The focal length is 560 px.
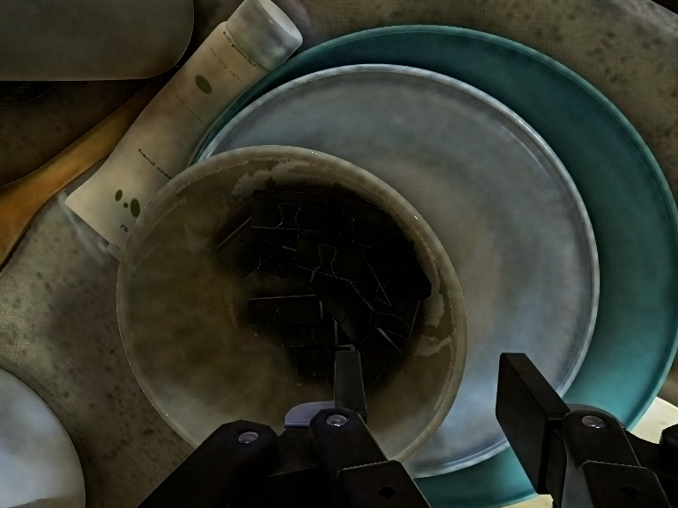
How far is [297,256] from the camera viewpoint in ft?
0.929

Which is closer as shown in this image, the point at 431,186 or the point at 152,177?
the point at 431,186

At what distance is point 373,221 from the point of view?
0.260 meters

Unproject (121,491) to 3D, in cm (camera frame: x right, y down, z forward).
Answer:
(-15.7, 17.1, 40.0)

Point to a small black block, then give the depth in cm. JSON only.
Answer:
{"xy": [274, 214], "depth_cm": 26.5}

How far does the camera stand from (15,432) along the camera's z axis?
0.341 meters

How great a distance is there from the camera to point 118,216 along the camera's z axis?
0.332 meters

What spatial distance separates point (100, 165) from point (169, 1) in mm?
115

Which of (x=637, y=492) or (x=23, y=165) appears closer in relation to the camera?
(x=637, y=492)

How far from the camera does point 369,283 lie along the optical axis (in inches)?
11.27

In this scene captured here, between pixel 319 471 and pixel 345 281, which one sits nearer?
pixel 319 471

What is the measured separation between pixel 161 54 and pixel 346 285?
149 mm

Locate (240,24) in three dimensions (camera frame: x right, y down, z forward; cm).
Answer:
(-4.6, -10.8, 26.2)

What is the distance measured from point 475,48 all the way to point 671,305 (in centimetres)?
15.4

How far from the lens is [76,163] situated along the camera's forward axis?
0.333 meters

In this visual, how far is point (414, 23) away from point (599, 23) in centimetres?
8.5

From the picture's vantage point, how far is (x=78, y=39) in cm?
21.5

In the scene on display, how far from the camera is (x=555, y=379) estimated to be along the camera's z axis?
28.0cm
